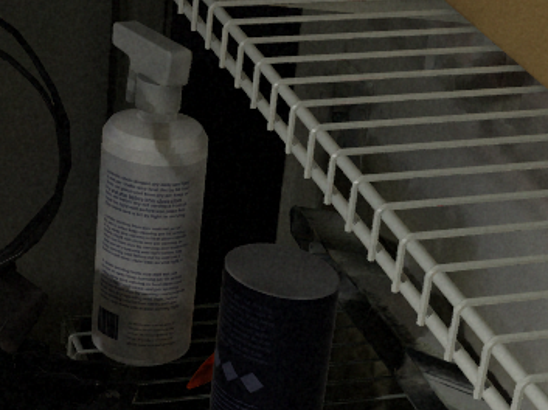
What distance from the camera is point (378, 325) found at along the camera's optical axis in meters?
1.289

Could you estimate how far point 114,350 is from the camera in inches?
47.48

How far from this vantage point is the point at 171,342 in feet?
3.966

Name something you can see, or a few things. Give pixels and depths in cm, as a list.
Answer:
- dark can (277,398): 110.5 cm
- white spray container (145,241): 115.7 cm

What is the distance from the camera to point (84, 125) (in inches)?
95.17

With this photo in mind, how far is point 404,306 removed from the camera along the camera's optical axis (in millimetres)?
1273

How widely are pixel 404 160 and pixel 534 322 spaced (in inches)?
9.87

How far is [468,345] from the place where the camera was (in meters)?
1.304

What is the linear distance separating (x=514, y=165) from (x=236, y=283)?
0.414m

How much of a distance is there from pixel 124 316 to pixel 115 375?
1.516 meters

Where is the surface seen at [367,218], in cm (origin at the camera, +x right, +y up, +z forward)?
(8.8, -1.3, 148.2)

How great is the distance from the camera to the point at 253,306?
1075mm

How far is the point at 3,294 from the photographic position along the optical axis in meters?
0.942

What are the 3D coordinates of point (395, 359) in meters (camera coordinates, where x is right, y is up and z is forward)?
(0.097, -0.124, 1.257)

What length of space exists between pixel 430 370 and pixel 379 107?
322 millimetres
